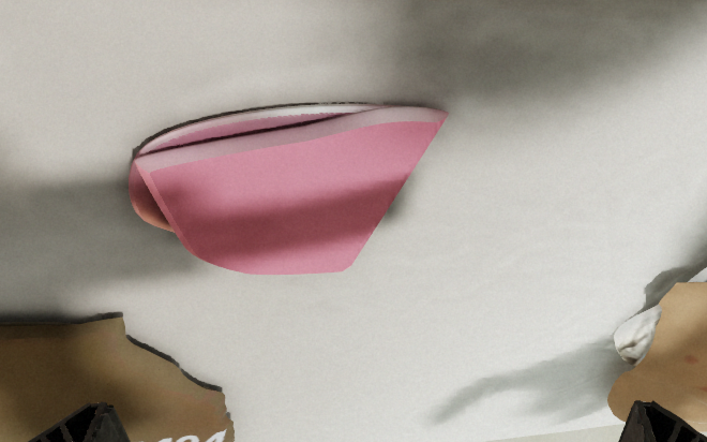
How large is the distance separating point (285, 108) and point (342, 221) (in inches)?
2.14

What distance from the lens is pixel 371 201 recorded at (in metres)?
0.220

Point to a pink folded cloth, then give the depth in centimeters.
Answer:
(230,188), 19.9 centimeters

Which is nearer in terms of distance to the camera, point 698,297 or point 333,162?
point 333,162

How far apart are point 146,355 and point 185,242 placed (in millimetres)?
100

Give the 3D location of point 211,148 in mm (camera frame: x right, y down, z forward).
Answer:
(-41, -20, 187)

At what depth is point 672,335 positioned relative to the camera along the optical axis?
34.2 cm

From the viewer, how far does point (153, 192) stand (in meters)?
0.198

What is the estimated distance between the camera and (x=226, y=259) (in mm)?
229

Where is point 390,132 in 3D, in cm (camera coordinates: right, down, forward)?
(1.2, -2.7, 19.3)

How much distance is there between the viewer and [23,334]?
0.259 meters

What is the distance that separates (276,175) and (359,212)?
40 mm

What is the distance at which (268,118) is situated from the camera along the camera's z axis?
0.186 meters

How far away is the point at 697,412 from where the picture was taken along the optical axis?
16.56 inches

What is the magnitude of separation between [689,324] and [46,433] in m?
0.331

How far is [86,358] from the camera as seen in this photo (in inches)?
11.02
